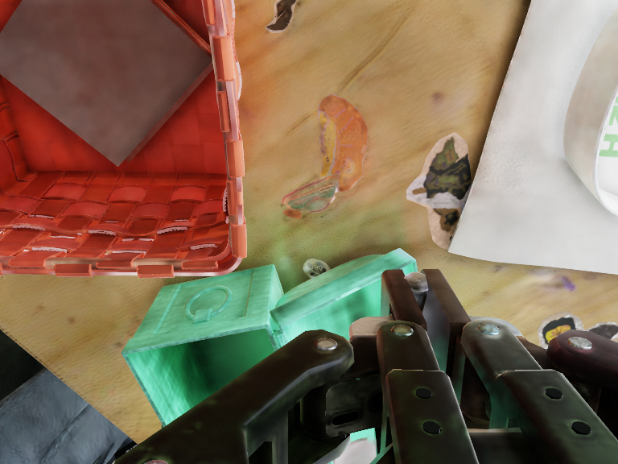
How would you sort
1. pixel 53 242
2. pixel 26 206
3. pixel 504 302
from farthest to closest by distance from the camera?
pixel 504 302 > pixel 26 206 > pixel 53 242

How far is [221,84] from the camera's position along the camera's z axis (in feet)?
0.549

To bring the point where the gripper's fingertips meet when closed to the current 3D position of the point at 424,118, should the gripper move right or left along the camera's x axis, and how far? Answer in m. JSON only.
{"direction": "right", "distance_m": 0.024}

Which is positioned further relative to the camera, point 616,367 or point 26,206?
point 26,206

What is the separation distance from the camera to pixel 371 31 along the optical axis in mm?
238

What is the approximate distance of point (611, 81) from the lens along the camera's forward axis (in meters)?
0.211

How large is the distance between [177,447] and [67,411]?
0.477 meters

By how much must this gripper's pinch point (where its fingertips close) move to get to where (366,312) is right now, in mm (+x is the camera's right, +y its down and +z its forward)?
(2, 27, 145)

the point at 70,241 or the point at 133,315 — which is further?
the point at 133,315

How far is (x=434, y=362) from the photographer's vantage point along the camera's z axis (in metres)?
0.110

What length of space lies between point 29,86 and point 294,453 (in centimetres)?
20.1

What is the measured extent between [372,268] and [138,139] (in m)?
0.128

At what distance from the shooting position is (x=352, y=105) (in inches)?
10.04

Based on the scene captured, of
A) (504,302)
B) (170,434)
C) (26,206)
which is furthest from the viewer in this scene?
(504,302)

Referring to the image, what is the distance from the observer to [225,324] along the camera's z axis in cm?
25.6

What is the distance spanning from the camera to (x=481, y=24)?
0.236 meters

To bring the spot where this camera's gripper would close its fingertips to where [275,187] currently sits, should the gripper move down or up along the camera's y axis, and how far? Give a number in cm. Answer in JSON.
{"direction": "up", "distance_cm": 4.4}

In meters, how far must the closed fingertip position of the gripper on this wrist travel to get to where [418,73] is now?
0.124

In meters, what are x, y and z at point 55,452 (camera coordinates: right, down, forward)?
(-0.228, 0.197, 0.475)

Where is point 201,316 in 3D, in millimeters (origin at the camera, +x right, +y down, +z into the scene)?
(-54, 43, 268)

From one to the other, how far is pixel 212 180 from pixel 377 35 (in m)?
0.106

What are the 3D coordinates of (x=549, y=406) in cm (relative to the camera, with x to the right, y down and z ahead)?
(4.1, 3.0, 9.1)

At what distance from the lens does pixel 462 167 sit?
0.889 feet

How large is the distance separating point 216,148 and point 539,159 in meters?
0.158

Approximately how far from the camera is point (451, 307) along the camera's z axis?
139mm

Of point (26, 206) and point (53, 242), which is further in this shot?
point (26, 206)
